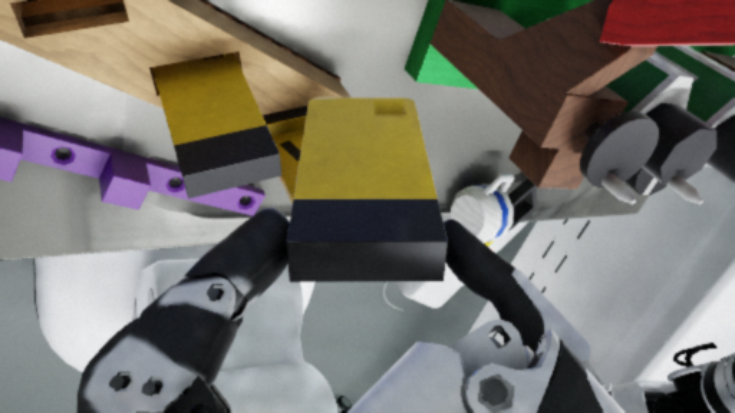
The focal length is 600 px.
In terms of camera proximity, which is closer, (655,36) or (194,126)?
(655,36)

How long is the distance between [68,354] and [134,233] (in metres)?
0.808

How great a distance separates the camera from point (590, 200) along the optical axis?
0.485 metres

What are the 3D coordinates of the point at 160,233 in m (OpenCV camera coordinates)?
(-0.119, 0.015, 0.341)

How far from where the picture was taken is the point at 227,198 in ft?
1.102

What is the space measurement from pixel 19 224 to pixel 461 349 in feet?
0.974

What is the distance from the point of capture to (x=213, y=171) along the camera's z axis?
217 millimetres

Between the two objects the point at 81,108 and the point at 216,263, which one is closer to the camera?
the point at 216,263

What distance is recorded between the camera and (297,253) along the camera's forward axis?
13.4 cm

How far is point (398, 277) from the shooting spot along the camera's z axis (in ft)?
0.454

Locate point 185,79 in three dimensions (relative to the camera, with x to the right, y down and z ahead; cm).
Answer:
(-7.7, -5.4, 25.3)

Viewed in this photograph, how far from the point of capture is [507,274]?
0.137 metres

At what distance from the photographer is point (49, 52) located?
0.230 m

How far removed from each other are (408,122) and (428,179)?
0.037 metres

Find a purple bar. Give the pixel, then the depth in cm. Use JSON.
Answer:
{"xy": [134, 169], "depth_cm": 29.2}

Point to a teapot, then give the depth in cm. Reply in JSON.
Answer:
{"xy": [487, 225], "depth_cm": 38.8}

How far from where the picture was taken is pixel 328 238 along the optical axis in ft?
0.437

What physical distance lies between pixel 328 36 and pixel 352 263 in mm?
197

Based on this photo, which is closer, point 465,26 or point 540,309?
point 540,309
